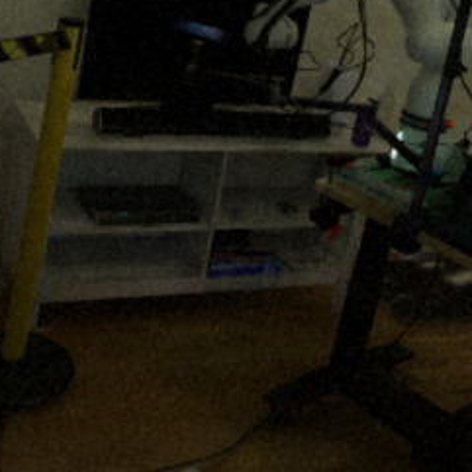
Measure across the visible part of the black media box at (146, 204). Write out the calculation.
Physical size ≈ 37.7 cm
Opposite edges: (80, 204), (197, 204)
Size in pixels = 197 - 80 = 117 px
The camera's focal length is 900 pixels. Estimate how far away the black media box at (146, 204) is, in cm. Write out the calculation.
Distance = focal length · physical size / size in pixels = 900 · 37.7 / 117 = 290.0 cm
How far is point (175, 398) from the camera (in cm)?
262.3
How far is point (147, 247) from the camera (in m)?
3.111
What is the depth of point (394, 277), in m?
3.686
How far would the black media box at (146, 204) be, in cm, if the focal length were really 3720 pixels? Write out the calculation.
Distance = focal length · physical size / size in pixels = 3720 · 37.7 / 117 = 1198.7 cm
